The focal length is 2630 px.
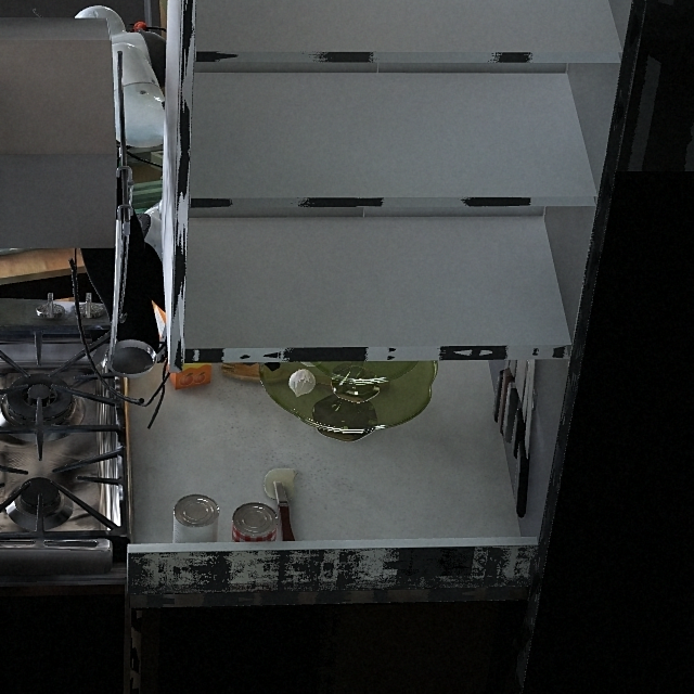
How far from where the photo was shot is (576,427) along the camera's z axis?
418.8 cm

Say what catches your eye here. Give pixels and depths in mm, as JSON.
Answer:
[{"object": "small garlic bulb", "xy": [297, 384], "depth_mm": 4509}, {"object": "stovetop", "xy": [116, 535], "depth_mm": 4360}, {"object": "knife", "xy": [519, 492], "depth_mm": 4418}, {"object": "hanging ladle", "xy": [120, 355], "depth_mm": 4151}]

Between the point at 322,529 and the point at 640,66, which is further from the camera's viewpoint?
the point at 322,529

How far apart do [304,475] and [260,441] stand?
109mm

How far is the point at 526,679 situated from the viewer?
15.135 ft

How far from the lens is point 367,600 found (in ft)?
14.434

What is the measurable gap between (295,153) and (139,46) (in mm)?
882

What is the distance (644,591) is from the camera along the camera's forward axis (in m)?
4.477

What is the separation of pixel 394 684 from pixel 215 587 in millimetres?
428

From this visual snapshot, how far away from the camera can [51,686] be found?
4.509m

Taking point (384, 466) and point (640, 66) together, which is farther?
point (384, 466)

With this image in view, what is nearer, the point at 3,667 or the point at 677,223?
the point at 677,223

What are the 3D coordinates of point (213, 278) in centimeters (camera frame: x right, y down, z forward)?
(-20.8, -10.7, 408.0)

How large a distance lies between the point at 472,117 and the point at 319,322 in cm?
39.2

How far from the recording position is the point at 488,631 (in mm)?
4497

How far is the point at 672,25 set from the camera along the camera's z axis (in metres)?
4.070

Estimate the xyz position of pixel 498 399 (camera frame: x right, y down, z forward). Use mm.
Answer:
(266, 92, 4616)

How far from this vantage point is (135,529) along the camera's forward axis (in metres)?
4.433
